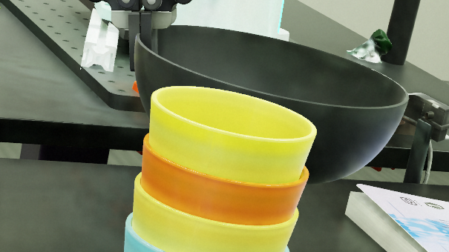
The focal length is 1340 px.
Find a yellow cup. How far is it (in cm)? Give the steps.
Pixel: (185, 132)
Opposite edges: (150, 117), (308, 152)
Size in the image = √((308 - 150)² + (152 - 117)²) = 162 px
Actual size ≈ 7.3 cm
Depth = focal length · actual size / size in the image = 1340 · 7.3 / 162 = 60.4 cm
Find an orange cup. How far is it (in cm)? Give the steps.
Pixel: (252, 204)
Opposite edges: (141, 168), (298, 201)
Size in the image = √((298 - 141)² + (201 - 168)²) = 160 px
Actual size ≈ 7.3 cm
Depth = focal length · actual size / size in the image = 1340 · 7.3 / 160 = 61.1 cm
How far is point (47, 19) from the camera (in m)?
1.26
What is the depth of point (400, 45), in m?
1.47
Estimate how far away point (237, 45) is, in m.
0.91
